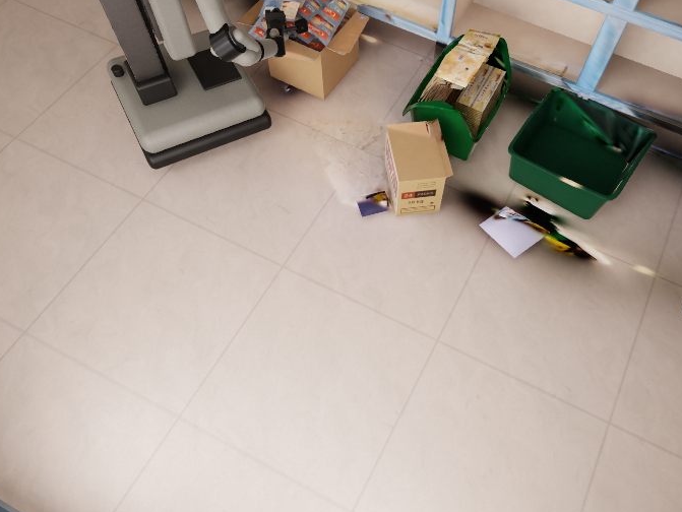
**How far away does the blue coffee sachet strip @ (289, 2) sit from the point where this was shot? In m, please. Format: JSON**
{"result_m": 2.08}

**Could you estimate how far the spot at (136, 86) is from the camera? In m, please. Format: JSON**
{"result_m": 2.03}

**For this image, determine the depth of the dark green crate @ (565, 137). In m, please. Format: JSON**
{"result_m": 2.24}

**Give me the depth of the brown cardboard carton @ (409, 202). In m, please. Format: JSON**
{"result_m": 2.00}

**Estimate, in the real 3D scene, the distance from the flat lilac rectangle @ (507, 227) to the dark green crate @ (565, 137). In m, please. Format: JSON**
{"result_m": 0.58}

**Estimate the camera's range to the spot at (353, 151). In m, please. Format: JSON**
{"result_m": 2.23}

